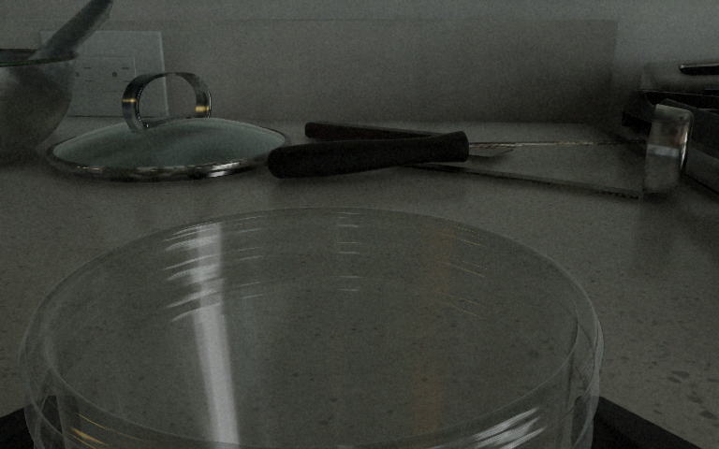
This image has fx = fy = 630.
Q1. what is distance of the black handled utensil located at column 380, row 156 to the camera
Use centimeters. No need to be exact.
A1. 41 centimeters

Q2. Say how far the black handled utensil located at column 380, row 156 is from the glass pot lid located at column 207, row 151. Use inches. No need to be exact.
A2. 5 inches

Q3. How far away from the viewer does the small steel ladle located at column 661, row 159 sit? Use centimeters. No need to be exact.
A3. 35 centimeters

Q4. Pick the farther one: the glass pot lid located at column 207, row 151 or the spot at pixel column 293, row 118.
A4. the spot at pixel column 293, row 118

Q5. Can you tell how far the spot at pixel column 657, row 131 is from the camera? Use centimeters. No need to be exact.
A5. 35 centimeters

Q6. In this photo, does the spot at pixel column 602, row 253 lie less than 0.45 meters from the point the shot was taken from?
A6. yes

